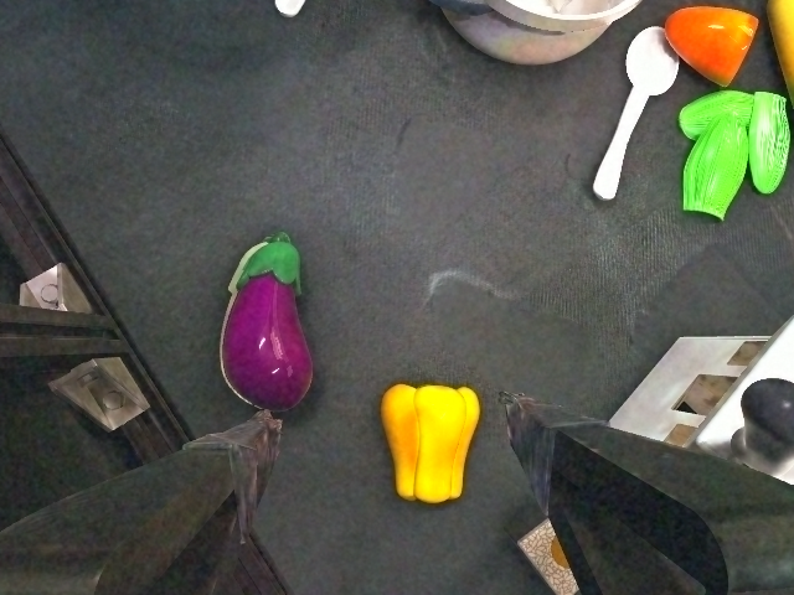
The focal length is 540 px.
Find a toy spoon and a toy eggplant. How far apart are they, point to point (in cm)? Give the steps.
Toy spoon: pixel (655, 48), depth ≈ 30.7 cm
Toy eggplant: pixel (273, 343), depth ≈ 23.4 cm
Gap across the image ≈ 25.7 cm
Depth gap = 30.7 - 23.4 = 7.3 cm
Straight-line distance = √(gap across the image² + depth gap²) = √(25.7² + 7.3²) = 26.7 cm
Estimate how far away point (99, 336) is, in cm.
24.0
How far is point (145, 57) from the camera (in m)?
0.274
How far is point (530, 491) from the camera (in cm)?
27.8
